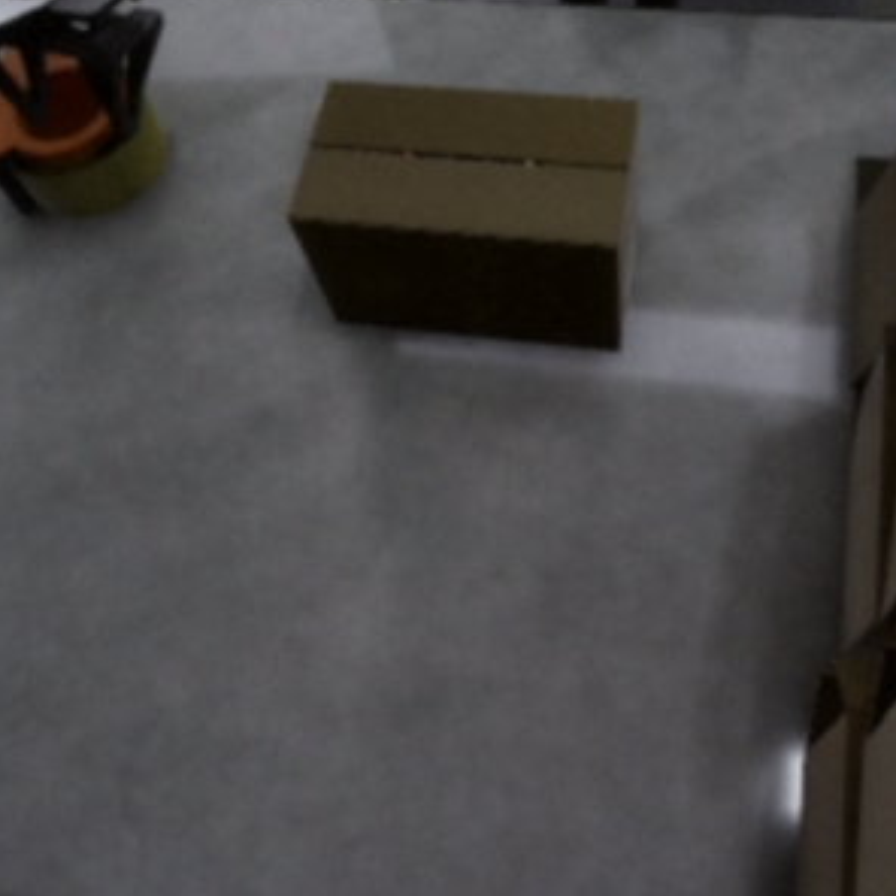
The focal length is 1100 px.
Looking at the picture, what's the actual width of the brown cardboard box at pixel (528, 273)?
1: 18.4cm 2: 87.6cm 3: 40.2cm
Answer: 1: 18.4cm
